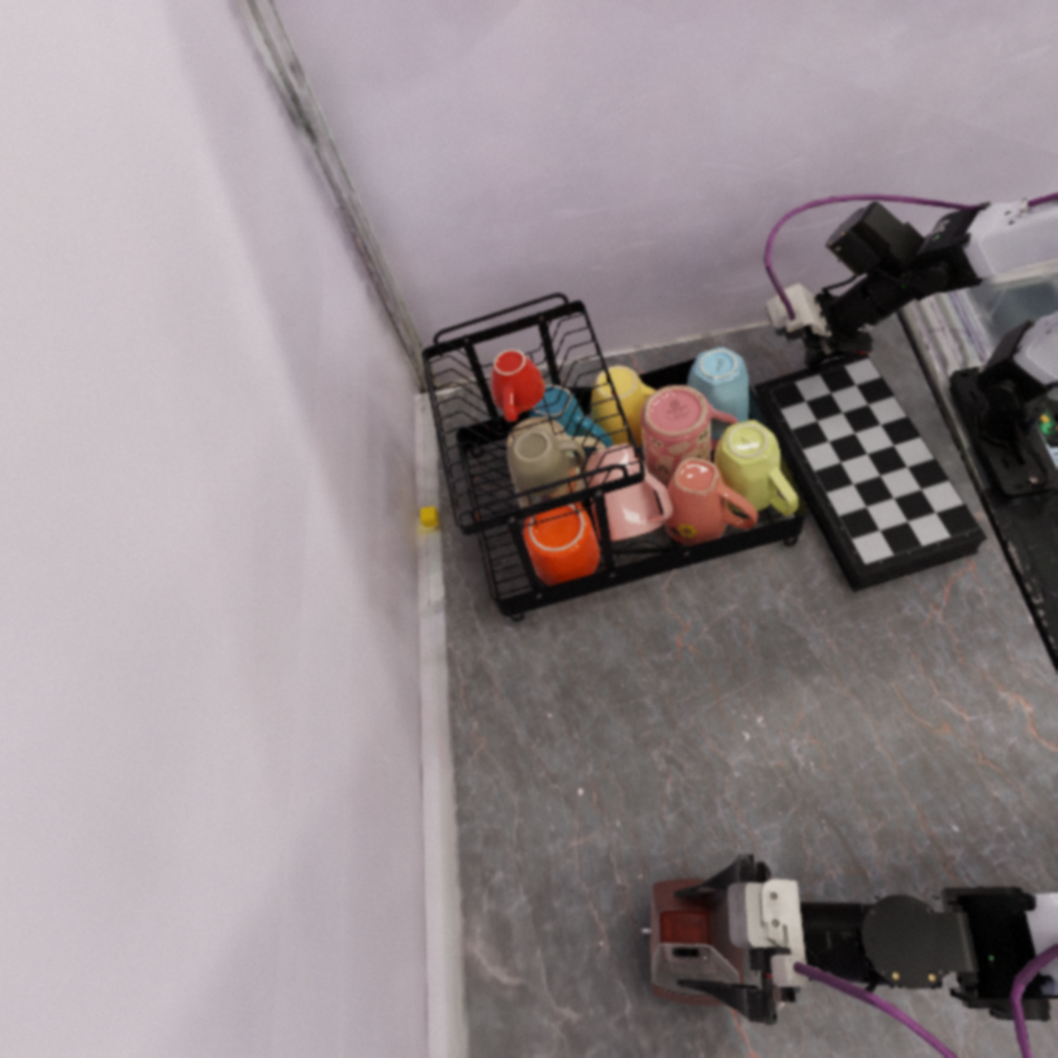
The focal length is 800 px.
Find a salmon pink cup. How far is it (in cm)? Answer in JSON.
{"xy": [705, 485], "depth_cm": 95.5}
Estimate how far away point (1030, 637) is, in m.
0.93
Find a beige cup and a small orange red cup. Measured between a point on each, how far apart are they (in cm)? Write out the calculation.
Beige cup: pixel (543, 467), depth ≈ 86.4 cm
Small orange red cup: pixel (518, 384), depth ≈ 93.5 cm
Offset in the image plane ≈ 10.5 cm
Depth offset = 93.5 − 86.4 = 7.1 cm
Straight-line distance = √(offset in the image plane² + depth offset²) = √(10.5² + 7.1²) = 12.7 cm
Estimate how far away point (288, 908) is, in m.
0.60
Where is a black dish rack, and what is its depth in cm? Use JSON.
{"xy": [597, 582], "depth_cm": 100.4}
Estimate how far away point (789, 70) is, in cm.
92.6
